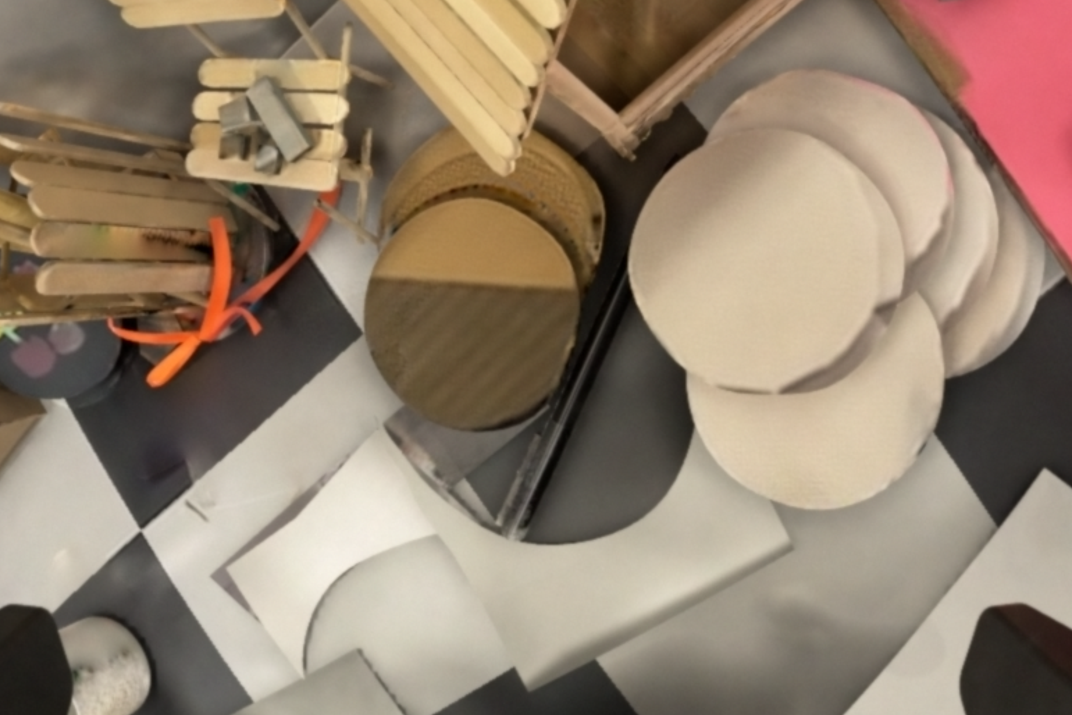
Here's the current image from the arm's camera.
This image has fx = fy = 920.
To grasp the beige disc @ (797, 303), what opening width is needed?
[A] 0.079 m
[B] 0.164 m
A
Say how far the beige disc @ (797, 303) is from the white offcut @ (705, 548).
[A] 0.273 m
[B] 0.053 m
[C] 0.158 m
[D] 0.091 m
D
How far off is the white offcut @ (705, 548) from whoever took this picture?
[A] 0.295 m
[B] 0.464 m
A
